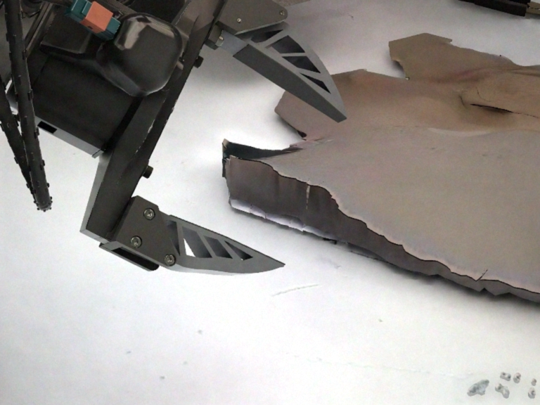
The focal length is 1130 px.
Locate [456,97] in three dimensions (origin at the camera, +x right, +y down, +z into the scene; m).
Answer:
(0.160, -0.090, 0.969)

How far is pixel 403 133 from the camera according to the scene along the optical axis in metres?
0.90

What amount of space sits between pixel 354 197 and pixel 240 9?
0.27 m

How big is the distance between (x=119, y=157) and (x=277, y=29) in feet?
0.37

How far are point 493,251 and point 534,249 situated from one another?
0.03 metres

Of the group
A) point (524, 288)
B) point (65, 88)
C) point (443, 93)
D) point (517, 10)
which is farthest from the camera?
point (517, 10)

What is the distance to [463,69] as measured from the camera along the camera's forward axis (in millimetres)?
997

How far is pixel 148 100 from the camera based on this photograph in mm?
544

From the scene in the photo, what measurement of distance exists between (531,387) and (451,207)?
15.3 centimetres

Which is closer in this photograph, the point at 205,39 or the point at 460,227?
the point at 205,39

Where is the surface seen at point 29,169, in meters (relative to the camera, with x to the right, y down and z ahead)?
(-0.106, -0.015, 0.499)

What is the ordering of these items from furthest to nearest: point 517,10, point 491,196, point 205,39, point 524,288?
point 517,10 → point 491,196 → point 524,288 → point 205,39

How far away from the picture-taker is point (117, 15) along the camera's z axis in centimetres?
51.3

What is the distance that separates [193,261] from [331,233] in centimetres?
28.5

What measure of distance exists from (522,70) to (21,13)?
24.49 inches

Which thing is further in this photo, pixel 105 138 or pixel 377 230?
pixel 377 230

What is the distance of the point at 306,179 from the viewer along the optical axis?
0.82 metres

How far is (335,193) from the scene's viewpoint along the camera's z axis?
81.4 centimetres

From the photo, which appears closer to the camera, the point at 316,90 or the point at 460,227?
the point at 316,90

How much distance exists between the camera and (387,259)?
2.654 feet

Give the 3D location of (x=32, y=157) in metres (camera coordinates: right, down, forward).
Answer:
(-0.104, -0.020, 0.494)

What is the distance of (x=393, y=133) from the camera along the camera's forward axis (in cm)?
89.8

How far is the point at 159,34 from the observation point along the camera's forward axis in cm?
50.5
